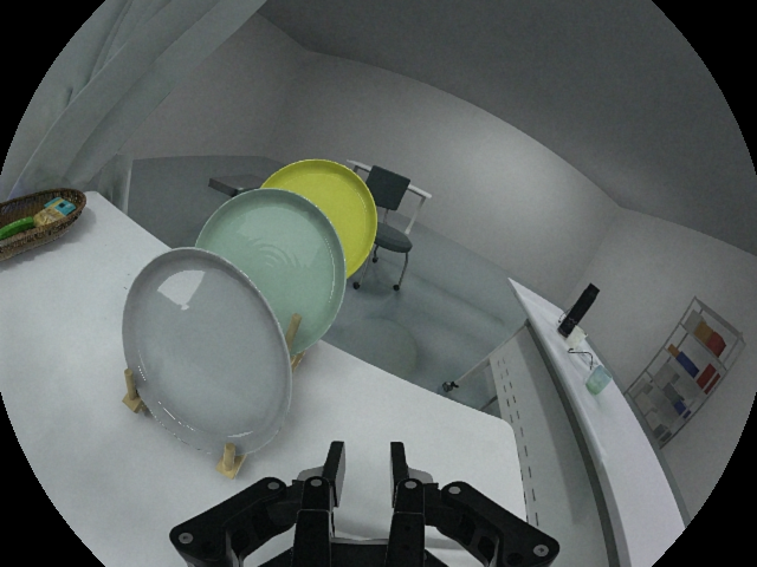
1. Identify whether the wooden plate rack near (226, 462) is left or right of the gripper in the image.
left
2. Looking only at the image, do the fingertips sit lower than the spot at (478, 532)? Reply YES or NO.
NO
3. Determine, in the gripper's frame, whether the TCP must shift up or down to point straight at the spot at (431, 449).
down
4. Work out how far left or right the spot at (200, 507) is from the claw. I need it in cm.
left: 15.4
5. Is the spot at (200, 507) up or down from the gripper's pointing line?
down
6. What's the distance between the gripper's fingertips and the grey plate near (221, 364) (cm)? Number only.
13.7
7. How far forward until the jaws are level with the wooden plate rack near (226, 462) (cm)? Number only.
3.0
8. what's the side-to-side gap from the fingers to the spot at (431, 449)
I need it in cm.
right: 7.8
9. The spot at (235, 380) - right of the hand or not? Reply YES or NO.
NO
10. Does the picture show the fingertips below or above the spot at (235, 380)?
below
